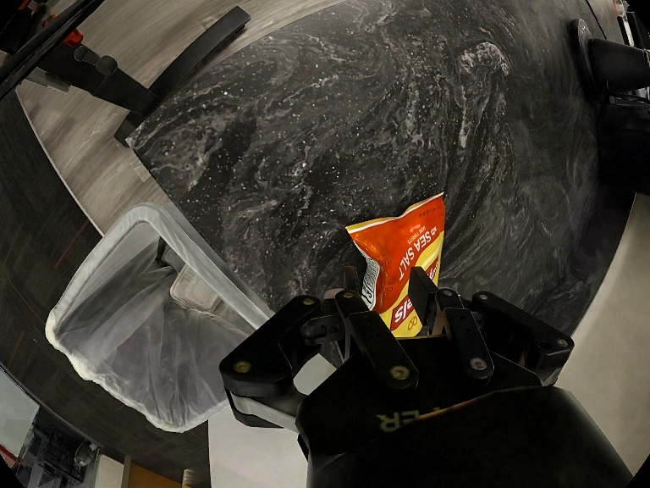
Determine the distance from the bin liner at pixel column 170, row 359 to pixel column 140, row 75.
101.0 cm
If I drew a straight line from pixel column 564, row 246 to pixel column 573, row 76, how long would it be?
34.8 cm
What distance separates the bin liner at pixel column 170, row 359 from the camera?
49.7 cm
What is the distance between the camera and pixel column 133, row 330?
48.2 cm
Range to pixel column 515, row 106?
24.7 cm
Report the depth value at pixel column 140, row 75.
71.3 cm
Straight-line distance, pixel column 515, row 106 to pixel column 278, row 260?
33.9 cm
